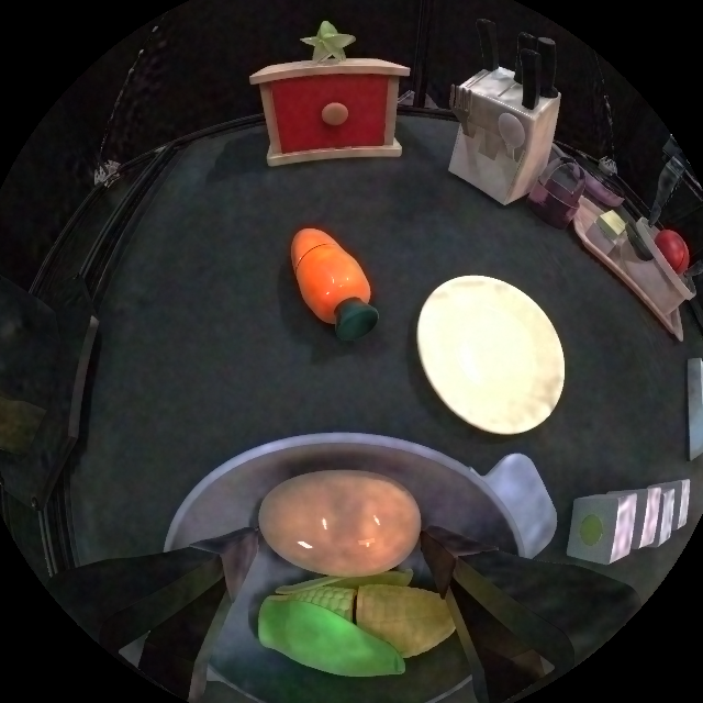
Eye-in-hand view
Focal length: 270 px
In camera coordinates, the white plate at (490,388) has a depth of 0.130 metres.
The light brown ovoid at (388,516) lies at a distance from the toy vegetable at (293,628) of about 0.056 metres.
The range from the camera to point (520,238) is 0.188 metres.
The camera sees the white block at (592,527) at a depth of 0.078 metres.
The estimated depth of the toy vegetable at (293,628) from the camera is 0.054 metres.
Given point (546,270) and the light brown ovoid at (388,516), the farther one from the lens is point (546,270).
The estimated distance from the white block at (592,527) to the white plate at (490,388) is 0.107 metres.
